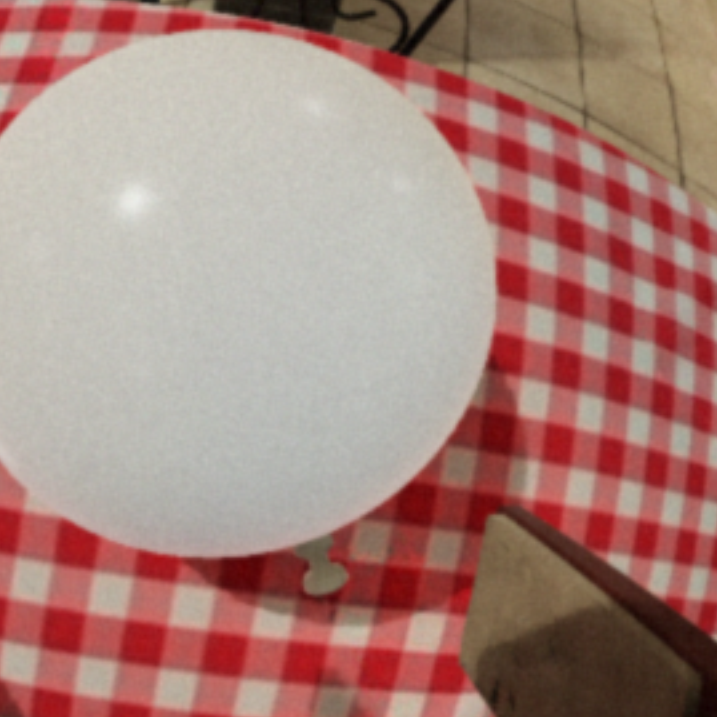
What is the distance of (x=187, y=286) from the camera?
3.58 inches

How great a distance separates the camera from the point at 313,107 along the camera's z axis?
4.05 inches

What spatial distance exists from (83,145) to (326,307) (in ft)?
0.166

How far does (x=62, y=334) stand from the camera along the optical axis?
0.091 metres

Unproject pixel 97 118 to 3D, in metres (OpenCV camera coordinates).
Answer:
(-0.043, -0.046, 0.096)

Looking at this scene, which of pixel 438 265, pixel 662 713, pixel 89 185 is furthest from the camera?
pixel 438 265

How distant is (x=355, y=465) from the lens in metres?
0.115

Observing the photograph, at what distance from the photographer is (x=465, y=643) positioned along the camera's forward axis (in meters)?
0.074

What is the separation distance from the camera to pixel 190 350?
0.093m

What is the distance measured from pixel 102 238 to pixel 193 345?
0.076 ft

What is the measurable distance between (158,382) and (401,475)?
2.41 inches

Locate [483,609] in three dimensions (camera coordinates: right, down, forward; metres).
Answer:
(0.017, 0.030, 0.071)

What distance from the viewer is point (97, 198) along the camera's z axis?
0.091 metres

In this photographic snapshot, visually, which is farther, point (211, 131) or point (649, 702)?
point (211, 131)

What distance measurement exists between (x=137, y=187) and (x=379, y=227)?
4.0 centimetres

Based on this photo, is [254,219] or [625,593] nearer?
[625,593]

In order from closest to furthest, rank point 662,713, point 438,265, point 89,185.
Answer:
point 662,713
point 89,185
point 438,265

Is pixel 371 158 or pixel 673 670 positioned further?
pixel 371 158

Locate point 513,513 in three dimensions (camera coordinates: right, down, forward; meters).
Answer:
(0.020, 0.018, 0.073)

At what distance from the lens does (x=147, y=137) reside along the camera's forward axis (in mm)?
93

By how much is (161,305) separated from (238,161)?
27 millimetres

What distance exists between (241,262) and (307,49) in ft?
0.195

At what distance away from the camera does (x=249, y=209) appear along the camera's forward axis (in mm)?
93
